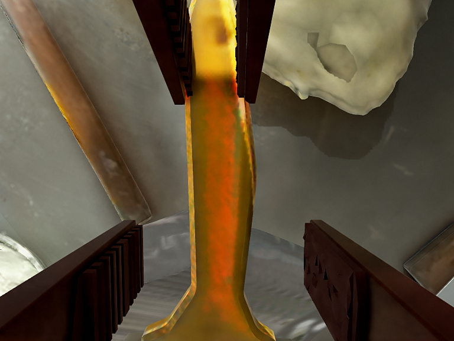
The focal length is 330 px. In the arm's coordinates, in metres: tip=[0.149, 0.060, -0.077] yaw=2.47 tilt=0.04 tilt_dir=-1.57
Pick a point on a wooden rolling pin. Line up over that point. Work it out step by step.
Wooden rolling pin: pixel (49, 62)
Where the gripper would land: (223, 247)
Offset right in the image ≈ -0.161 m
Offset up in the image ≈ 0.114 m
Image right, in the arm's axes = (cos(yaw), sin(yaw)) = (cos(2.47), sin(2.47)) = (-0.783, 0.622)
Image up, in the arm's axes = (-sin(yaw), cos(yaw)) = (-0.622, -0.783)
Move = offset right × image right + offset up × image up = -0.161 × (-0.783, 0.622) + 0.114 × (-0.622, -0.783) = (0.055, -0.189) m
New position = tip + move = (0.149, 0.060) + (0.055, -0.189) = (0.204, -0.129) m
Length of the move = √(0.055² + (-0.189)²) = 0.197 m
Lined up already (within 0.02 m)? 0.197 ≥ 0.02, so no
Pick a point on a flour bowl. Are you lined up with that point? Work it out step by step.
Flour bowl: pixel (33, 259)
Where the gripper would land: (223, 247)
Offset right in the image ≈ -0.173 m
Offset up in the image ≈ -0.060 m
Image right, in the arm's axes = (cos(yaw), sin(yaw)) = (cos(2.47), sin(2.47)) = (-0.783, 0.622)
Image up, in the arm's axes = (-sin(yaw), cos(yaw)) = (-0.622, -0.783)
Move = offset right × image right + offset up × image up = -0.173 × (-0.783, 0.622) + (-0.060) × (-0.622, -0.783) = (0.173, -0.061) m
New position = tip + move = (0.149, 0.060) + (0.173, -0.061) = (0.322, -0.001) m
Length of the move = √(0.173² + (-0.061)²) = 0.183 m
Lined up (within 0.02 m)? 0.183 ≥ 0.02, so no
